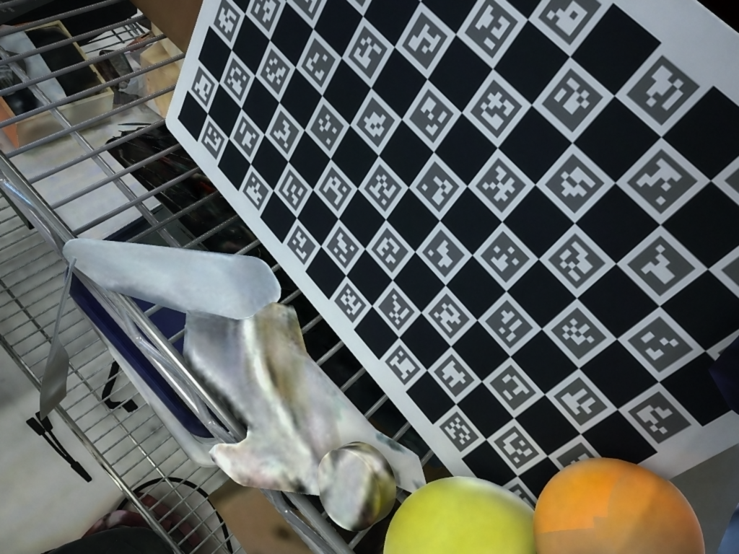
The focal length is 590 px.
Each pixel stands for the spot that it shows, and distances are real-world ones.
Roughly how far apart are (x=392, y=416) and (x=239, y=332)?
9.16 inches

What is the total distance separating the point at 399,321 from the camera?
10.92 inches

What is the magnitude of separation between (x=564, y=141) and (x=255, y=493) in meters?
0.596

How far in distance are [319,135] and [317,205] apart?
35 mm

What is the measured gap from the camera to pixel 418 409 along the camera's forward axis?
0.936ft

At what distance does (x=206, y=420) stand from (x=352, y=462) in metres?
0.088

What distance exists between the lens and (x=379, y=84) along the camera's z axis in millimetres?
248

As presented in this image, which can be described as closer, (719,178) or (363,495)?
(719,178)

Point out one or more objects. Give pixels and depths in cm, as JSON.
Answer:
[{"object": "crumpled whitish wrapping", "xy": [276, 367], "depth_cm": 30.6}, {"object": "pale flat plastic strip", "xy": [166, 270], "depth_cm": 31.8}]

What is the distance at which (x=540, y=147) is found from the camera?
213 mm

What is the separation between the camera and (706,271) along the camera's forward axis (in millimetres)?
191

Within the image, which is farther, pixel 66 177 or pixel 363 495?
pixel 66 177

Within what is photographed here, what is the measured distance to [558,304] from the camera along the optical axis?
0.740ft

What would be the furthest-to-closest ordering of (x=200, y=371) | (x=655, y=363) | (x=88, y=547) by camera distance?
(x=88, y=547) > (x=200, y=371) > (x=655, y=363)

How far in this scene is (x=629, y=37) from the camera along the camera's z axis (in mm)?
186

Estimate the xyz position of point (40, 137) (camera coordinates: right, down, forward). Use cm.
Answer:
(-43.6, -18.5, 77.8)

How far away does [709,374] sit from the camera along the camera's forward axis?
199 millimetres

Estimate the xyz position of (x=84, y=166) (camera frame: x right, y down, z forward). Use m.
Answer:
(-0.389, -0.151, 0.800)
